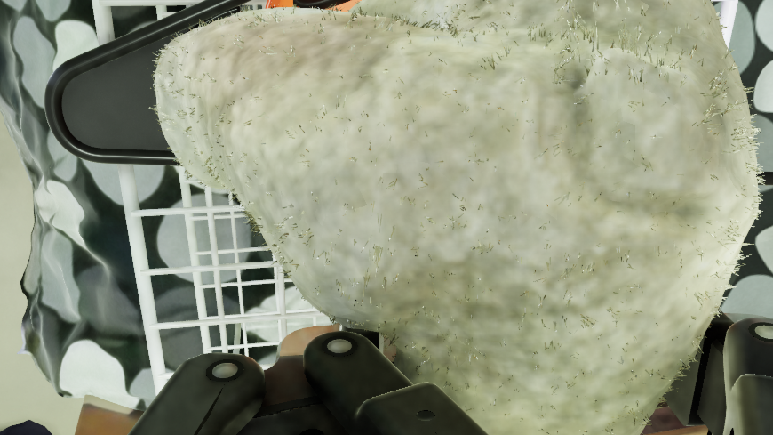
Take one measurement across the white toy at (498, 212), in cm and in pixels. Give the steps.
True span ≈ 7.3 cm
Edges: (281, 266), (755, 149)
Apparent span = sqrt((755 - 281)^2 + (266 - 149)^2) = 488 px
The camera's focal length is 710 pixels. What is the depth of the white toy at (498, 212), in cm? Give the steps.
Depth = focal length * true span / apparent span = 710 * 7.3 / 488 = 10.6 cm
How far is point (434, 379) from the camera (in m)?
0.128
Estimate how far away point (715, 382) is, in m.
0.126
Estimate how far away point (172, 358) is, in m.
0.731
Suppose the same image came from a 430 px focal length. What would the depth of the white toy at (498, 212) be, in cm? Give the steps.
Depth = focal length * true span / apparent span = 430 * 7.3 / 488 = 6.4 cm
